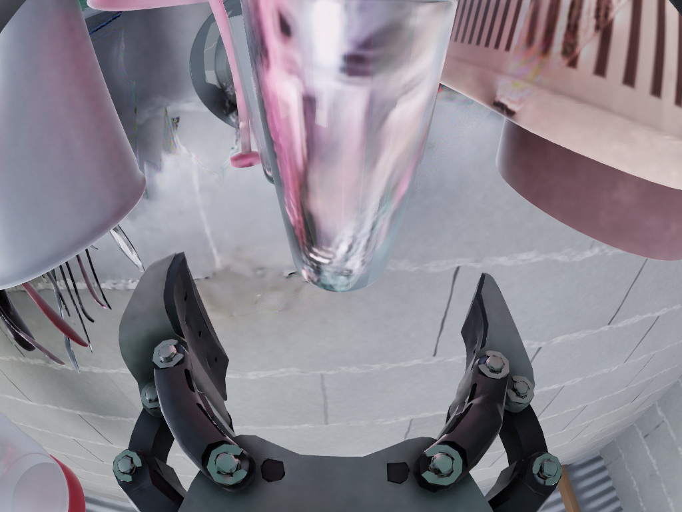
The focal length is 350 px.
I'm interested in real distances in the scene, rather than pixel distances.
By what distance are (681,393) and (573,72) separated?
1898mm

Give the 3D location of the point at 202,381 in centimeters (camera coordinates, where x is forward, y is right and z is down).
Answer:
(8.6, -3.8, 3.5)

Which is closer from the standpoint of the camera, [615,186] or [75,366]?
[615,186]

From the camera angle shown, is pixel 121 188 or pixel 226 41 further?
pixel 226 41

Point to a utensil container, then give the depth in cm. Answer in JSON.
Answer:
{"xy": [42, 220], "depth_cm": 11.8}

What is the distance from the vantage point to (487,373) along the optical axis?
0.079 meters

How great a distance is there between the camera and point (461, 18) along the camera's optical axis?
17.1 centimetres

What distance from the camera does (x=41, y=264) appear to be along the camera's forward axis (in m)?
0.122

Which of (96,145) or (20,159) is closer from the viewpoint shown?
(20,159)

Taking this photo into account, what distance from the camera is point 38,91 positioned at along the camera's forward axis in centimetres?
10.2

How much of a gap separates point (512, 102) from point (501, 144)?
0.102 meters

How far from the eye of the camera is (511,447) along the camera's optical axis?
0.262 ft

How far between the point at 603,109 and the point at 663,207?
0.086m

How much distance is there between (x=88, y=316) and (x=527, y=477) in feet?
0.799

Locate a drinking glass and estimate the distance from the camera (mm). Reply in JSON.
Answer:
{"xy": [347, 166], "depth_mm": 107}

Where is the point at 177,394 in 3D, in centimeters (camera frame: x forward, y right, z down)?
(6.7, -3.7, 3.1)

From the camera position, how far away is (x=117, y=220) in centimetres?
15.5

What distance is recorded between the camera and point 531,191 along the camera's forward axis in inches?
7.12

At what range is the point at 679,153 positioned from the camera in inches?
3.00
